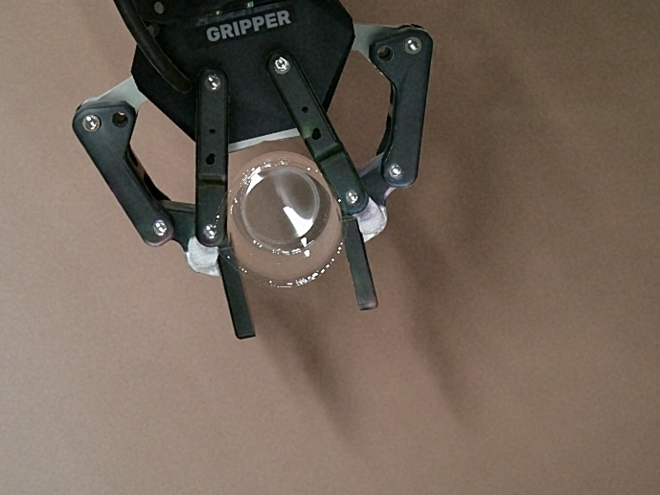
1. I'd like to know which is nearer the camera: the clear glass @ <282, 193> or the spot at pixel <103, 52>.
clear glass @ <282, 193>
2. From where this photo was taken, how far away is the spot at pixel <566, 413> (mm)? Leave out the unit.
661
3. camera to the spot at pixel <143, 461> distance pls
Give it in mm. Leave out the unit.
661
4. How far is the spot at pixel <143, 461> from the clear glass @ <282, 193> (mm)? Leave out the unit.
152
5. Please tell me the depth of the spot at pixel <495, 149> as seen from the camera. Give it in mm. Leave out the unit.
700
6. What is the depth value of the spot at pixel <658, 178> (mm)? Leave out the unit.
692
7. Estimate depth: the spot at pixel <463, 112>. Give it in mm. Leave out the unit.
707
